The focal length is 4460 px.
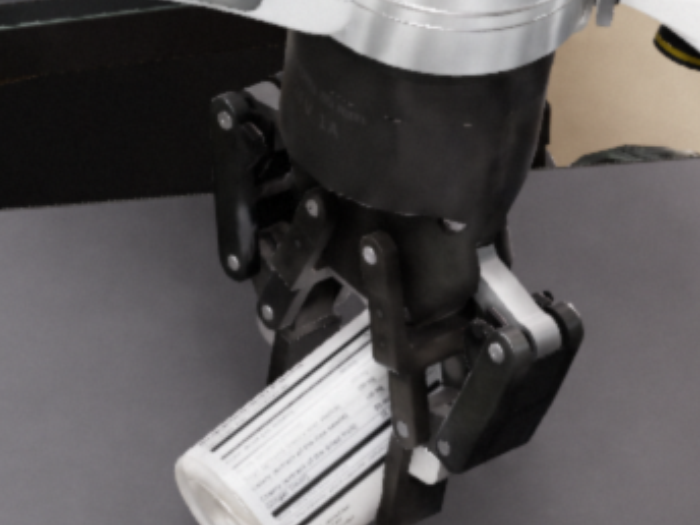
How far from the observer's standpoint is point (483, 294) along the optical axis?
1255 millimetres

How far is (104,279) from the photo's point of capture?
147.2 centimetres

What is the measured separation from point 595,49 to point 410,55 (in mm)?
1486

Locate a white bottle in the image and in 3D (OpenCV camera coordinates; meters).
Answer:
(322, 446), at (-0.008, 0.054, 1.304)

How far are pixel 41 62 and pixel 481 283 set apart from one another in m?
0.368

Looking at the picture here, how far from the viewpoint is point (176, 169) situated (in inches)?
85.91

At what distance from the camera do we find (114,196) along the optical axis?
2168 mm

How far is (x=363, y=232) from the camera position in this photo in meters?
1.278

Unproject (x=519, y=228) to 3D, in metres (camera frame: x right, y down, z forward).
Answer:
(0.057, -0.011, 1.489)

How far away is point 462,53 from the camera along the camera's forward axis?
3.917 ft

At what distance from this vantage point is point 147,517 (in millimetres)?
1394

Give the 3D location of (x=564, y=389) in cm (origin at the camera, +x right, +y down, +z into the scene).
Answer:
(6.9, 4.1, 143.5)

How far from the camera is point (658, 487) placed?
140.4 cm
